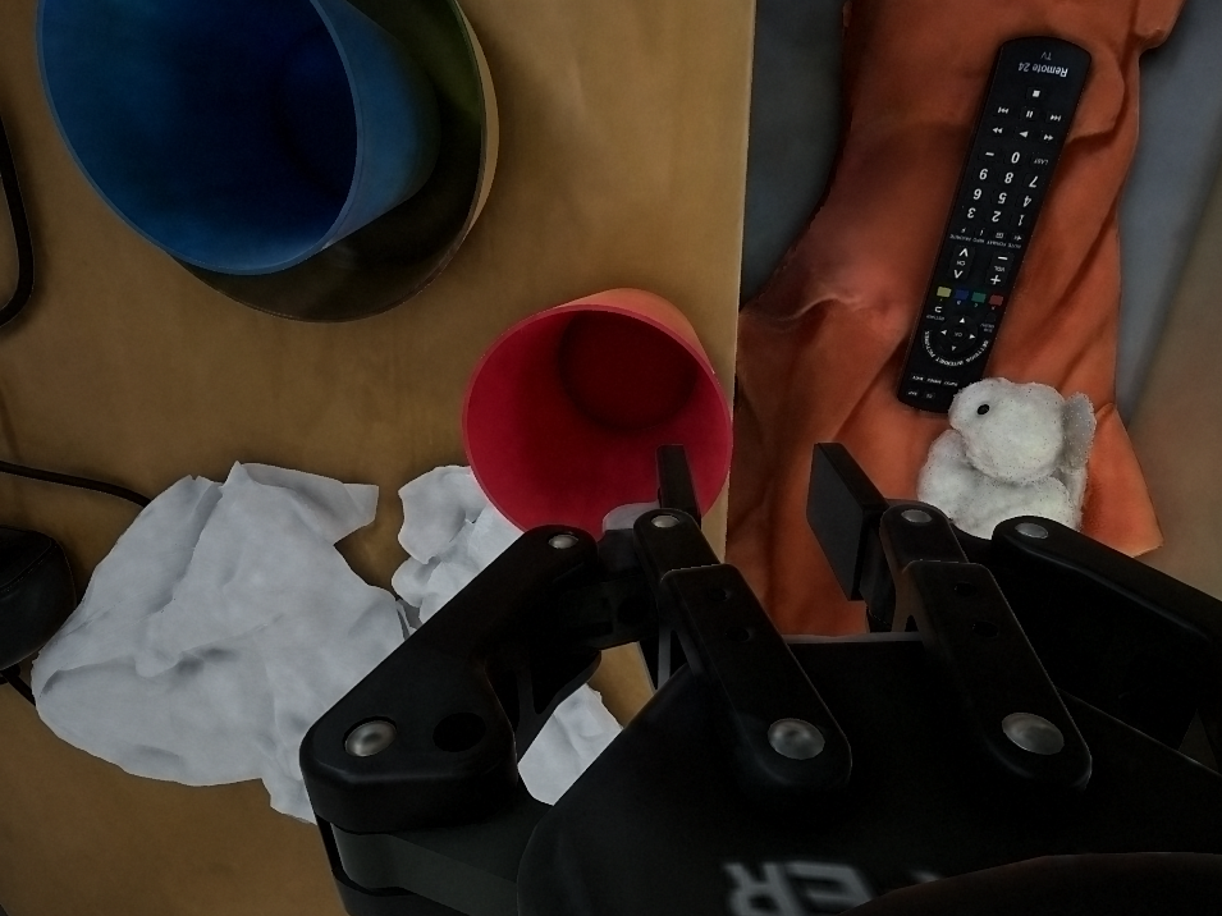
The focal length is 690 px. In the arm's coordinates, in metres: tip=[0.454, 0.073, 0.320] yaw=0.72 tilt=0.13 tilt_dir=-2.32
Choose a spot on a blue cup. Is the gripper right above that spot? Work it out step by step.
Blue cup: at (155, 117)
Where the gripper would land: (727, 269)
Gap right in the image ≈ -0.165 m
Gap up in the image ≈ 0.080 m
Image right, in the arm's axes = (cos(yaw), sin(yaw)) = (cos(0.72), sin(0.72)) = (0.752, 0.659)
Image up, in the arm's axes = (-sin(yaw), cos(yaw)) = (-0.659, 0.752)
Move = gap right · image right + gap up · image up = -0.165 · (0.752, 0.659) + 0.080 · (-0.659, 0.752) = (-0.177, -0.049) m
Goal = tip + move = (0.454, 0.073) + (-0.177, -0.049) = (0.277, 0.024) m
Distance to move = √((-0.177)² + (-0.049)²) = 0.184 m
Lined up (within 0.02 m)? 0.184 ≥ 0.02, so no
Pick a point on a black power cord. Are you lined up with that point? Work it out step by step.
Black power cord: at (18, 305)
Where the gripper would land: (727, 269)
Gap right in the image ≈ -0.282 m
Gap up in the image ≈ 0.016 m, ignoring height (the point only appears below the landing spot because of the viewpoint)
Image right, in the arm's axes = (cos(yaw), sin(yaw)) = (cos(0.72), sin(0.72)) = (0.752, 0.659)
Image up, in the arm's axes = (-sin(yaw), cos(yaw)) = (-0.659, 0.752)
Move = gap right · image right + gap up · image up = -0.282 · (0.752, 0.659) + 0.016 · (-0.659, 0.752) = (-0.223, -0.174) m
Goal = tip + move = (0.454, 0.073) + (-0.223, -0.174) = (0.231, -0.101) m
Distance to move = √((-0.223)² + (-0.174)²) = 0.283 m
Lined up (within 0.02 m)? 0.283 ≥ 0.02, so no
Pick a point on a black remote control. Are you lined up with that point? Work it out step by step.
Black remote control: at (1026, 122)
Where the gripper would land: (727, 269)
Gap right in the image ≈ 0.162 m
Gap up in the image ≈ 0.088 m
Image right, in the arm's axes = (cos(yaw), sin(yaw)) = (cos(0.72), sin(0.72)) = (0.752, 0.659)
Image up, in the arm's axes = (-sin(yaw), cos(yaw)) = (-0.659, 0.752)
Move = gap right · image right + gap up · image up = 0.162 · (0.752, 0.659) + 0.088 · (-0.659, 0.752) = (0.064, 0.173) m
Goal = tip + move = (0.454, 0.073) + (0.064, 0.173) = (0.518, 0.246) m
Distance to move = √(0.064² + 0.173²) = 0.184 m
Lined up (within 0.02 m)? 0.184 ≥ 0.02, so no
